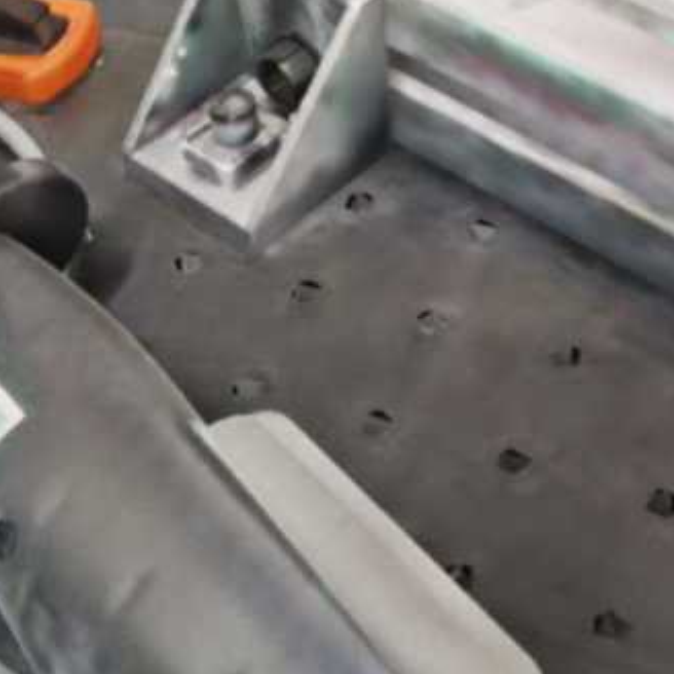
Input: Which is further into the scene, the surface at [284, 670] or the surface at [317, 81]?
Output: It would be the surface at [317, 81].
Input: From where this photo was taken, how far away is the surface at [134, 165]?
Output: Its depth is about 319 mm.
Input: the depth at the surface at [668, 518]?
Output: Maybe 253 mm.
Input: From the camera, how far is the surface at [428, 159]?
Output: I'd say 314 mm.
Input: how far is the surface at [428, 159] from the surface at [134, 165] in real life
Output: Roughly 59 mm.
Input: How far back from the lens is the surface at [181, 33]?
Output: Roughly 312 mm.
Input: What's the range from the camera to the surface at [97, 298]?
Output: It's 300 mm away.
